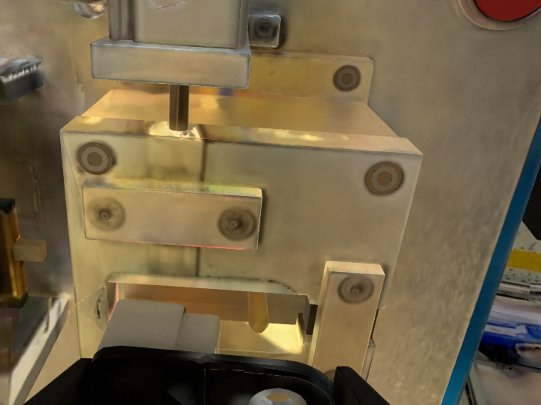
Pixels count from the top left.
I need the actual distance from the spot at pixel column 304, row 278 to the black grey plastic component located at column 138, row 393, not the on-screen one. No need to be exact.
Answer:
5 cm
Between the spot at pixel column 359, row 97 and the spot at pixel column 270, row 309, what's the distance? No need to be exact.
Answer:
9 cm
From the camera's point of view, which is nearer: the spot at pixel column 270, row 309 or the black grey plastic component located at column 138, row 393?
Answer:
The black grey plastic component located at column 138, row 393
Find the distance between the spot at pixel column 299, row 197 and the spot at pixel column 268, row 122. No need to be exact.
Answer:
2 cm
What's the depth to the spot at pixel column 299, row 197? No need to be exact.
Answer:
11 cm
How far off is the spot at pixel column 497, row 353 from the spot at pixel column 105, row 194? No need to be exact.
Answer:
118 cm
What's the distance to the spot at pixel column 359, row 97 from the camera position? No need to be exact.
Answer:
16 cm
